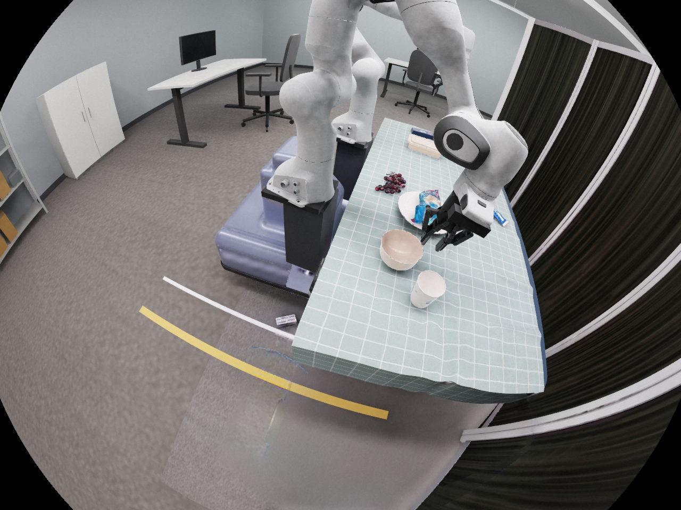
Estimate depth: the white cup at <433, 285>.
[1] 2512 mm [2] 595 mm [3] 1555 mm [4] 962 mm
2

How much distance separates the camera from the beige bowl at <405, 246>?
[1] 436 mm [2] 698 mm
2

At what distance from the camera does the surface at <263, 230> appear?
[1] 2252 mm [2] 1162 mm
2

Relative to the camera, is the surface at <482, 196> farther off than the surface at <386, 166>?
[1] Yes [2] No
2

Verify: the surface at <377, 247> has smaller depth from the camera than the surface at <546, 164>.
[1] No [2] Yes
2

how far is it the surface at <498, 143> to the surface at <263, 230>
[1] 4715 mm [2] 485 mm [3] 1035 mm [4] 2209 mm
3

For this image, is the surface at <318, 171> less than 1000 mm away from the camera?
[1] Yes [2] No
1

